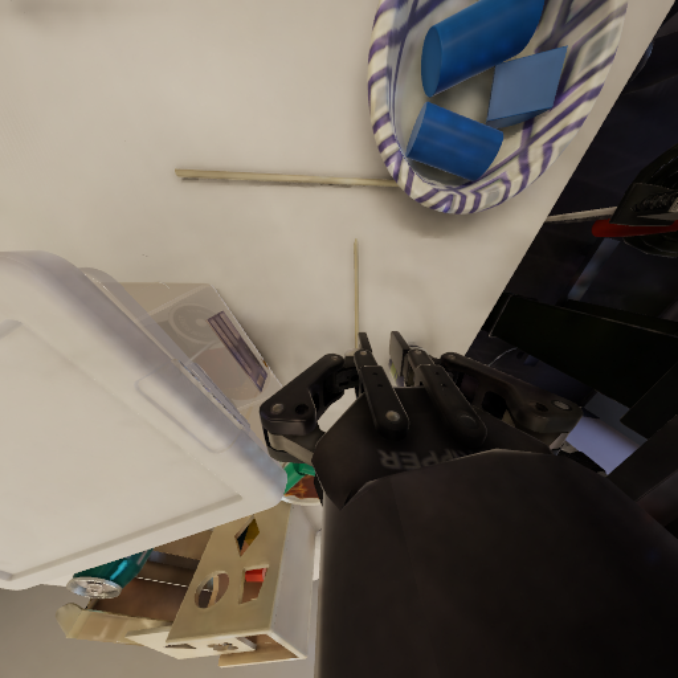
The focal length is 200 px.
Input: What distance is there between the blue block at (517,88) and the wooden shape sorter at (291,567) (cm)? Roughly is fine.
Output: 58 cm
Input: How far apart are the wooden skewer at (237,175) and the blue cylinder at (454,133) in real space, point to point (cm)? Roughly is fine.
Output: 17 cm
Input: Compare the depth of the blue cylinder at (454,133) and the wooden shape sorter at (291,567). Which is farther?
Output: The wooden shape sorter
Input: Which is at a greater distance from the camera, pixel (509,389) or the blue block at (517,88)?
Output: The blue block at (517,88)
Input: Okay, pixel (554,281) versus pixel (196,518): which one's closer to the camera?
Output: Pixel (196,518)
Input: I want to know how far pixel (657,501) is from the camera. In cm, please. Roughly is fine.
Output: 13 cm
